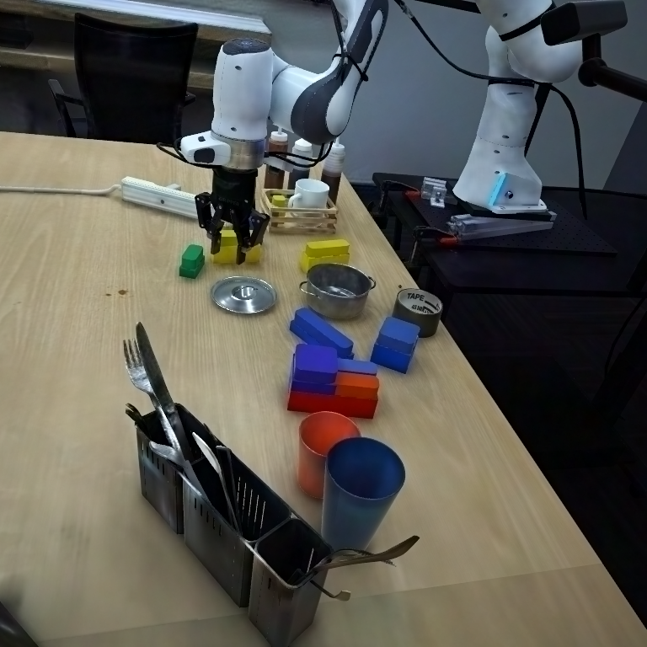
Is the blue cup located at <350, 515> or is the square blue block located at <388, 340> the farther one from the camera? Tell me briefly.
Farther: the square blue block
Is it the chair located at <127, 97> or the white power strip located at <141, 187> that's farther from the camera? Tell me briefly.
The chair, I'd say.
Please report the distance between the lens and the black cutlery holder located at <267, 561>. Measure in centimetres. Tell me briefly.
About 54.2 cm from the camera.
What's the depth to the red block located at <356, 402>? Measure in centimetres. Tell me briefly.
Roughly 80.8 cm.
